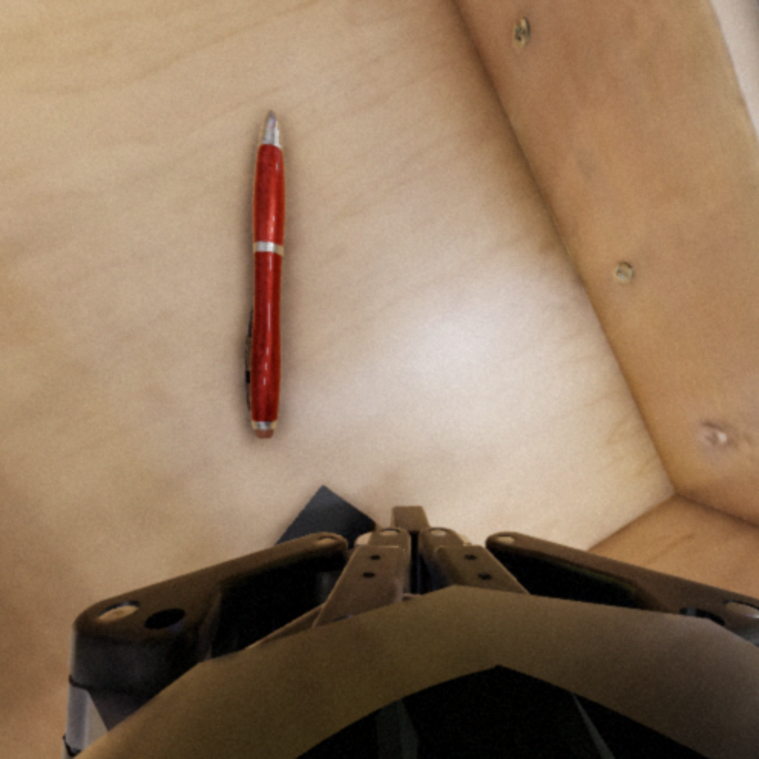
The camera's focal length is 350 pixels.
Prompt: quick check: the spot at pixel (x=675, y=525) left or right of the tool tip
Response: Right, judging by the image.

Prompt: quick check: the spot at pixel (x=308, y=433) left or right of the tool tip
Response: Left, judging by the image.

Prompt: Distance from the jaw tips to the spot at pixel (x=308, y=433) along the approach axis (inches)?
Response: Still 0.6 in.

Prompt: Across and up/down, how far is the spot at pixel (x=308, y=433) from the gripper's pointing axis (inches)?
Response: Shift 1.8 in to the left and 1.6 in up.

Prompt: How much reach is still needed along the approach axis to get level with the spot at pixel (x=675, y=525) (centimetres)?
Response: About 3.1 cm.

